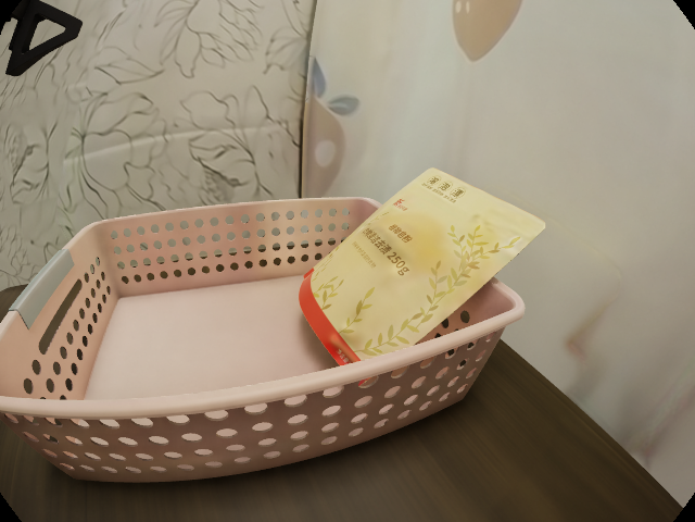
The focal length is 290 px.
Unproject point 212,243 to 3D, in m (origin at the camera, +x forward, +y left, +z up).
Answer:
(0.252, 0.128, 0.017)

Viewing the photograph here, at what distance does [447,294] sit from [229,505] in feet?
0.552

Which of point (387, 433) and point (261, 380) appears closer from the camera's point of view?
point (387, 433)

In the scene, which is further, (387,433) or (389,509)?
(387,433)

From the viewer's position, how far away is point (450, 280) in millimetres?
162

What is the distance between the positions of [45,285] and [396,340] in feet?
0.752

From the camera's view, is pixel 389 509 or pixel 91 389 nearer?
pixel 389 509

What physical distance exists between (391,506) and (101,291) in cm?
27.6

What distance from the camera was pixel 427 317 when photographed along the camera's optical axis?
0.160 m

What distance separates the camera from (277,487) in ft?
0.374

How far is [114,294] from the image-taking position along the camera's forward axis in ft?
0.717

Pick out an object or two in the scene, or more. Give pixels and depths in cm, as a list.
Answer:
- pink basket (188, 349): 19.0 cm
- yellow pouch (405, 287): 17.0 cm

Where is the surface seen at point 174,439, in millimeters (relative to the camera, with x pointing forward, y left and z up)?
(83, 67, -70)

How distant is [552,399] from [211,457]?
233 millimetres

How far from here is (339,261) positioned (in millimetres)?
211

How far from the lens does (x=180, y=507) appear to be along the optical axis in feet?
0.297

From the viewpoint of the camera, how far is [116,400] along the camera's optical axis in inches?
2.48

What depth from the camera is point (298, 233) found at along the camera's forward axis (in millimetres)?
284
